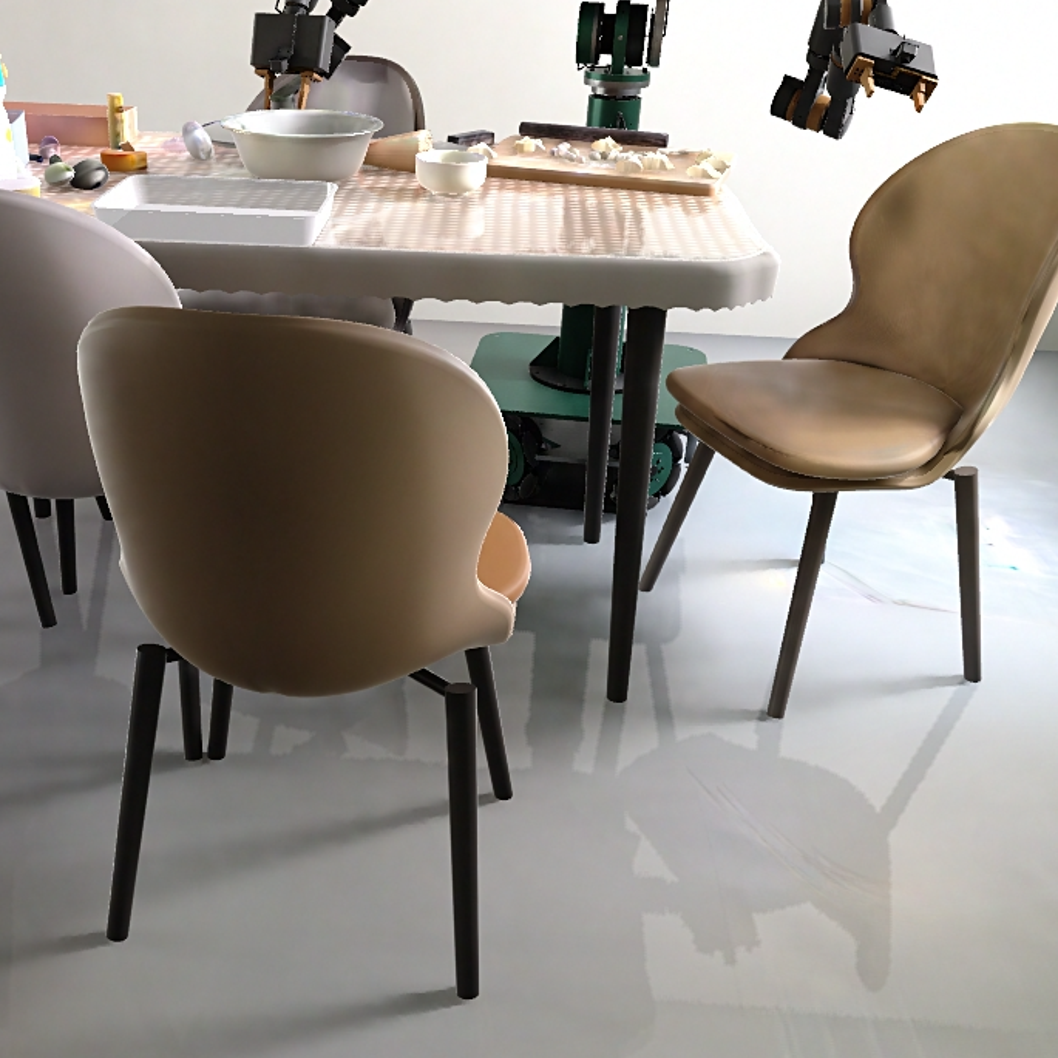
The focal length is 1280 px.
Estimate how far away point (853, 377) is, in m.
2.115
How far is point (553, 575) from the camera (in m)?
2.424
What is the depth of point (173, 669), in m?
2.109
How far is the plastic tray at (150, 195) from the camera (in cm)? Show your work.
True size ≈ 31.3 cm
Opposite edges: (89, 205), (330, 215)
Apparent size = √((330 − 89)² + (215 − 205)²) = 241 px
Distance = focal length × true size / apparent size = 1280 × 31.3 / 241 = 166.2 cm
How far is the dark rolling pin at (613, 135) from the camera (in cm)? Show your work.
True size ≈ 26.4 cm
Opposite edges: (519, 128), (668, 140)
Apparent size = √((668 − 519)² + (140 − 128)²) = 149 px
Distance = focal length × true size / apparent size = 1280 × 26.4 / 149 = 226.8 cm
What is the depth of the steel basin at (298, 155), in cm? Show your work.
True size ≈ 20.4 cm
Opposite edges: (236, 145), (368, 145)
Apparent size = 368 − 236 = 132 px
Distance = focal length × true size / apparent size = 1280 × 20.4 / 132 = 197.8 cm
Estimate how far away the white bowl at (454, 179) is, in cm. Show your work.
True size ≈ 10.5 cm
Opposite edges: (415, 173), (486, 173)
Apparent size = 486 − 415 = 71 px
Distance = focal length × true size / apparent size = 1280 × 10.5 / 71 = 189.3 cm
